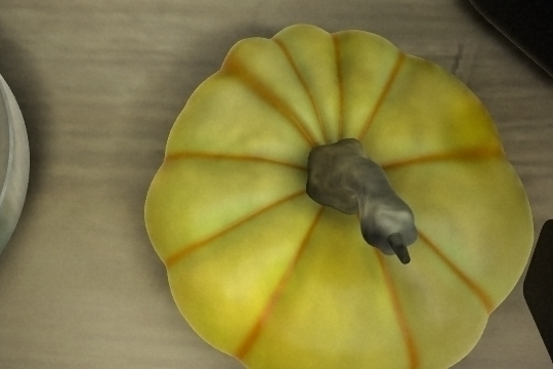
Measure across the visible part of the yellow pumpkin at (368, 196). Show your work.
Actual span ~ 12.4 cm
Edge pixels: (146, 196), (527, 196)
Span in the image = 527 - 146 = 381 px
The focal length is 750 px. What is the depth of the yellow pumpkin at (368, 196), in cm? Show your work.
Distance from the camera = focal length * actual span / span in the image = 750 * 12.4 / 381 = 24.4 cm
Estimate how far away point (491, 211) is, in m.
0.240
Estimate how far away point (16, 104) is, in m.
0.303
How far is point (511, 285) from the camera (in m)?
0.249
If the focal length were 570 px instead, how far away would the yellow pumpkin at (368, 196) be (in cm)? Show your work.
Distance from the camera = focal length * actual span / span in the image = 570 * 12.4 / 381 = 18.6 cm
